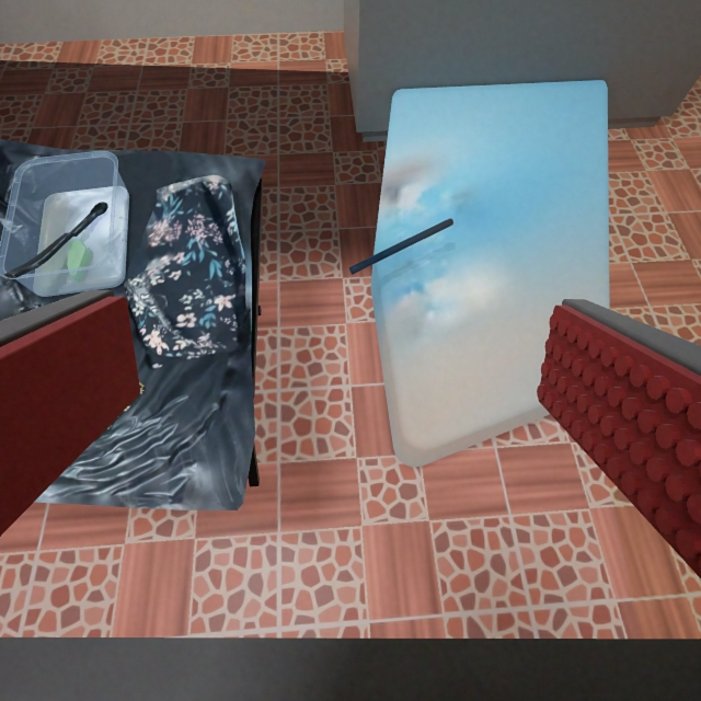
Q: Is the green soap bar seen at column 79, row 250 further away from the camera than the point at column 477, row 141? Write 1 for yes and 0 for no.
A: 0
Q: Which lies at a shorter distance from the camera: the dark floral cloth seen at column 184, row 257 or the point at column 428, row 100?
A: the dark floral cloth seen at column 184, row 257
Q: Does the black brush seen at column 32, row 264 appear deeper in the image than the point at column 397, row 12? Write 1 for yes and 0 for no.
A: 0
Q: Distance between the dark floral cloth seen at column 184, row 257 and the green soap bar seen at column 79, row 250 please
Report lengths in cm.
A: 12.8 centimeters
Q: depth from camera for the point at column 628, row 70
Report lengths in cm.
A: 114.4 centimeters
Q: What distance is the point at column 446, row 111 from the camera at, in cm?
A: 109.9 centimeters
